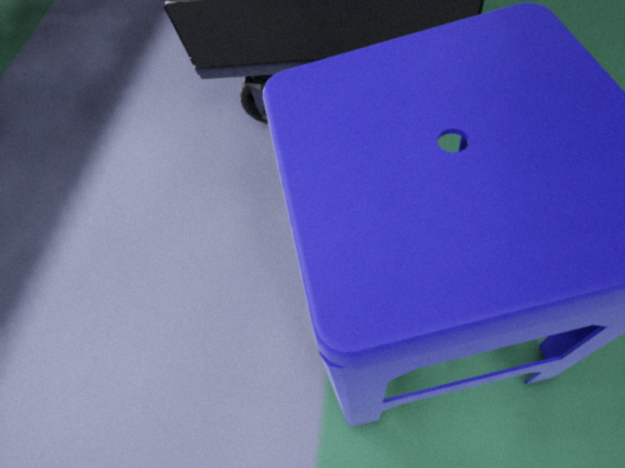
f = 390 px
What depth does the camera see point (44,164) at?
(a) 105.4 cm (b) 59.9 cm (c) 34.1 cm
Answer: a
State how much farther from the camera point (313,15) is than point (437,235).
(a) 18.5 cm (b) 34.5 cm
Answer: b
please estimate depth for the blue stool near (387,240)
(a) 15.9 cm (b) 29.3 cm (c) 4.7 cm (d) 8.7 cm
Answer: b
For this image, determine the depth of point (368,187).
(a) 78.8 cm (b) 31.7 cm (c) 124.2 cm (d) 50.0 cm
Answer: b
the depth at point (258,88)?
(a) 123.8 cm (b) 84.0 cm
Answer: b
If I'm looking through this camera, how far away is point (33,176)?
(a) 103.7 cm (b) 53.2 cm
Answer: a
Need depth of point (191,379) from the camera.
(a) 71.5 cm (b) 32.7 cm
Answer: a
